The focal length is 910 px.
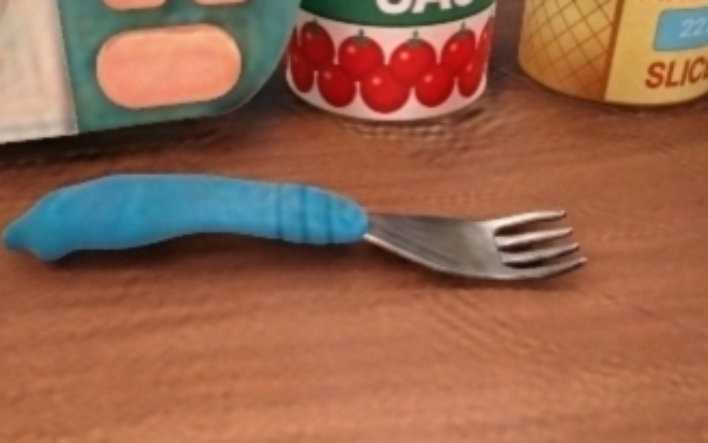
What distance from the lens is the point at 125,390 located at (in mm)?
174

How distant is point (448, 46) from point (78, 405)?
0.495ft

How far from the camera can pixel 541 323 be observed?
196 millimetres

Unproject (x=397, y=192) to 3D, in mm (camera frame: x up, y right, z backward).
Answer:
(8, 11, -240)

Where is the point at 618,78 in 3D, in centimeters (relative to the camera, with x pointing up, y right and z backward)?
(4.4, 8.1, -28.1)

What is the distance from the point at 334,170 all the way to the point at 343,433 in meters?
0.10

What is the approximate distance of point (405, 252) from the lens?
0.672 ft

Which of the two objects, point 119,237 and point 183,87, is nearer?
point 119,237

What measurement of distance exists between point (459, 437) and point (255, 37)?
11.9 centimetres

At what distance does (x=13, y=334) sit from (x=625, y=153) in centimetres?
17.2

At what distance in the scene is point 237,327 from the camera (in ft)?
0.63

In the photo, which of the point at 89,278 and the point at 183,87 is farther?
the point at 183,87

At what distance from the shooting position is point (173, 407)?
170 mm

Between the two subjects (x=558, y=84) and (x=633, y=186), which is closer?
(x=633, y=186)

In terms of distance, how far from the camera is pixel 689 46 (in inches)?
10.90

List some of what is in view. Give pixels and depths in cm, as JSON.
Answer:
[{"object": "blue handled fork", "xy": [448, 246], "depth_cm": 21.3}]

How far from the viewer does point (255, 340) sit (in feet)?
0.62

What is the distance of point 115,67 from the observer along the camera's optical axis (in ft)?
0.73
